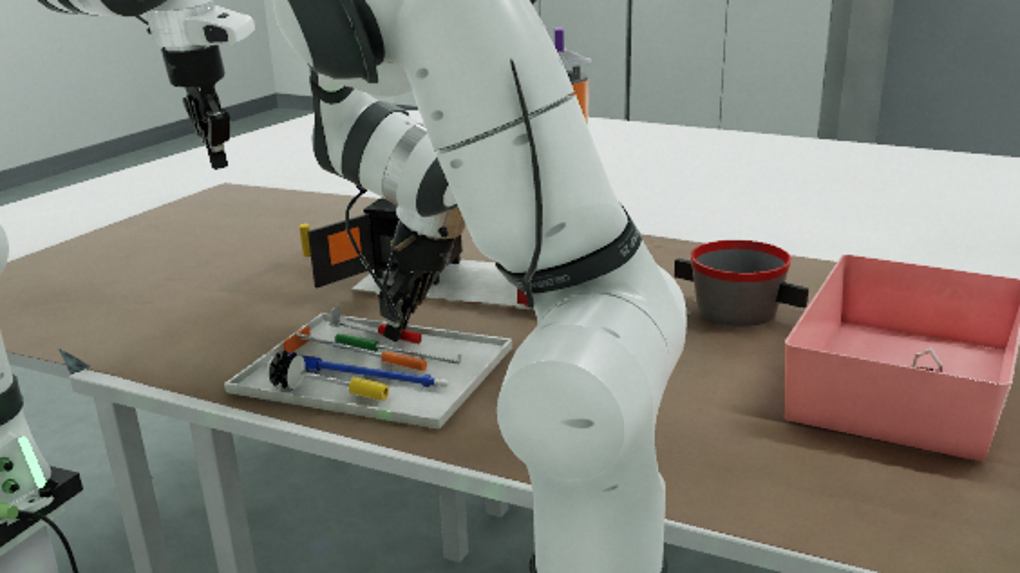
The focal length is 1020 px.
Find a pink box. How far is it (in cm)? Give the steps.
Location: (834, 376)
Opposite edges: (792, 331), (1014, 372)
Size in the image = sqrt((1014 - 792)^2 + (372 - 331)^2) = 226 px
True size: about 24.1 cm
Depth = focal length * true size / size in the image = 1020 * 24.1 / 226 = 108.8 cm
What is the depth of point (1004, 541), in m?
0.966
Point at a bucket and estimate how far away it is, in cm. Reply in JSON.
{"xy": [740, 275], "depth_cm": 137.0}
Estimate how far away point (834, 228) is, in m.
1.790
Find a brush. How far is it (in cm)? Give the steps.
Location: (281, 371)
Opposite edges: (267, 366), (388, 390)
Size in the image = sqrt((388 - 267)^2 + (390 - 366)^2) = 123 px
True size: about 15.7 cm
Depth = focal length * true size / size in the image = 1020 * 15.7 / 123 = 130.2 cm
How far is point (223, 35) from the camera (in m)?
1.320
